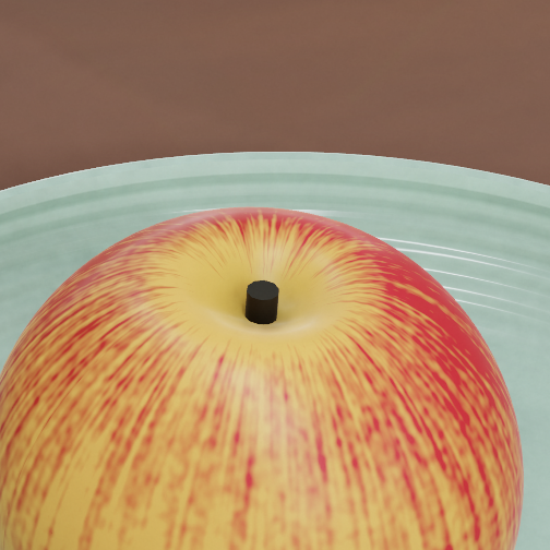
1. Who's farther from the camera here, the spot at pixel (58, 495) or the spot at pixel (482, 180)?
The spot at pixel (482, 180)
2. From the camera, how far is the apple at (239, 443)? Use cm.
44.4 cm
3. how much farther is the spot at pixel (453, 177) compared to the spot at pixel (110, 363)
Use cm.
10.8 cm
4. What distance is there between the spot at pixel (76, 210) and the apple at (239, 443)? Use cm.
11.7 cm
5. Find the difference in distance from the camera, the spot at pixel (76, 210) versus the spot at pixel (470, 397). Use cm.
9.3 cm
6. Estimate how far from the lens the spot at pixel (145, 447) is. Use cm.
44.6 cm
